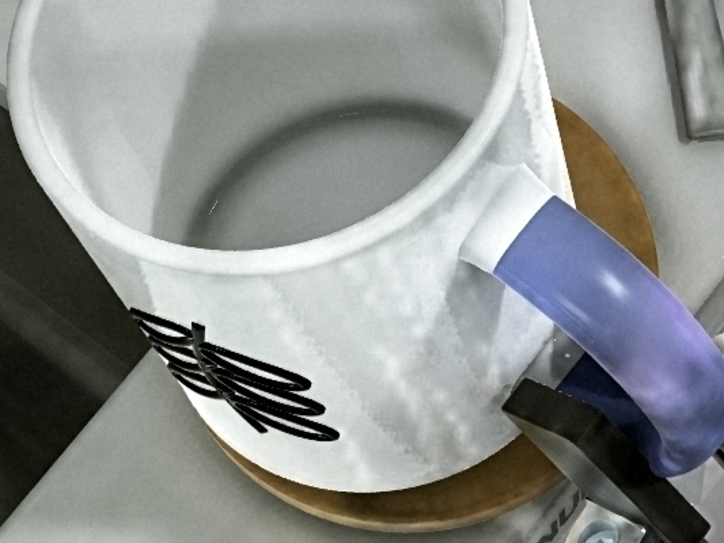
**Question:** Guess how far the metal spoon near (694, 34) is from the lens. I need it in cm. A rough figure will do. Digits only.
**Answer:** 42

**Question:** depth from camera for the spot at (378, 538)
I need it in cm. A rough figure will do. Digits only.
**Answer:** 39

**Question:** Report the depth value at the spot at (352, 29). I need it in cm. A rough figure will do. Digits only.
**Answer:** 37

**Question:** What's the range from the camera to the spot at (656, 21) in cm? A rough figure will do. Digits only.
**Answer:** 43

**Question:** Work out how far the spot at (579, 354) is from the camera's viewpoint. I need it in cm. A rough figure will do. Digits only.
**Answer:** 35

